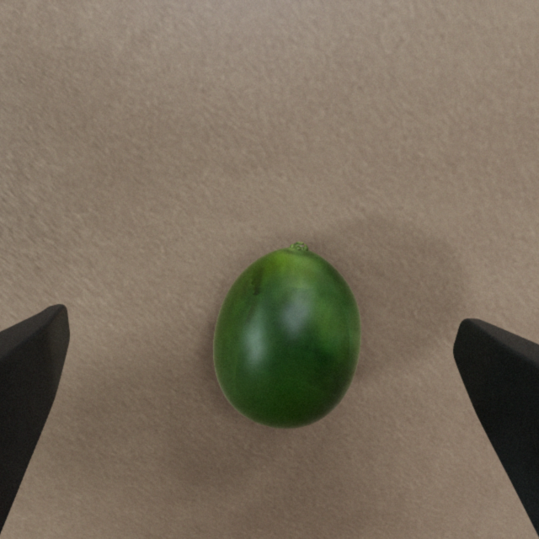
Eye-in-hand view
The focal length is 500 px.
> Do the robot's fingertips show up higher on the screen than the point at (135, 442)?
Yes
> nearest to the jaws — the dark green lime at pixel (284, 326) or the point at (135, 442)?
The dark green lime at pixel (284, 326)
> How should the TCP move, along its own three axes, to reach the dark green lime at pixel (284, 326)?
Right: 1.3 cm / down: 3.4 cm / forward: 6.3 cm
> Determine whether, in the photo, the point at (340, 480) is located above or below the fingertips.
Below
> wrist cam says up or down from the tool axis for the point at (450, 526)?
Down
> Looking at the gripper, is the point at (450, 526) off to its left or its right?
Right
